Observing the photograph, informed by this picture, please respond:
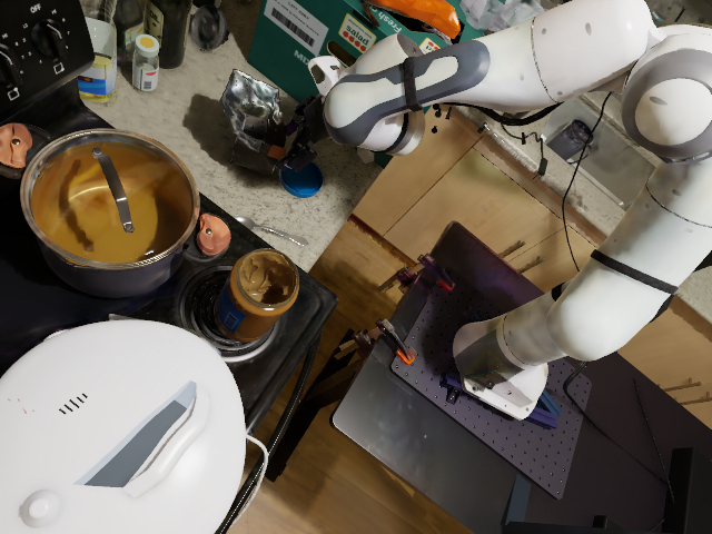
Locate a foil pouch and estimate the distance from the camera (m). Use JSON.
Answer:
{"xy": [255, 118], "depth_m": 0.948}

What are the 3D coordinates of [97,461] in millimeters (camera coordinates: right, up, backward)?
(-242, -181, -451)

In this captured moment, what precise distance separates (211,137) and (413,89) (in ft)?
1.764

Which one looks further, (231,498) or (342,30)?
(342,30)

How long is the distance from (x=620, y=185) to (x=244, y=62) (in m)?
1.493

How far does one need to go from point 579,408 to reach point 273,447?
0.693 meters

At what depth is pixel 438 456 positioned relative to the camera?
0.938 metres

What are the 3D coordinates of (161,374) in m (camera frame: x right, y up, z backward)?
(-0.204, -0.113, -0.506)

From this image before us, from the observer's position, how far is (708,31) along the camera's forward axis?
531 millimetres

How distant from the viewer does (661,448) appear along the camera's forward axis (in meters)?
1.180

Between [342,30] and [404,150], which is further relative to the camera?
[342,30]

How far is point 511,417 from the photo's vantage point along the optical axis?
102.8 cm

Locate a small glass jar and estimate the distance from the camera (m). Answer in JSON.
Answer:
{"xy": [146, 69], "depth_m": 0.925}

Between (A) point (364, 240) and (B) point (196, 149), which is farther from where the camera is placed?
(A) point (364, 240)

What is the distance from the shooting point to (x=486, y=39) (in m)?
0.601

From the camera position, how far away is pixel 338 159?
3.701ft

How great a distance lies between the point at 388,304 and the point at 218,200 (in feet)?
4.005

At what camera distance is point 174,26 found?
0.933m

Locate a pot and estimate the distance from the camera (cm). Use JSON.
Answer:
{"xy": [127, 280], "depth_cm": 69.3}

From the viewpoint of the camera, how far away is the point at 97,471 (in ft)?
1.468
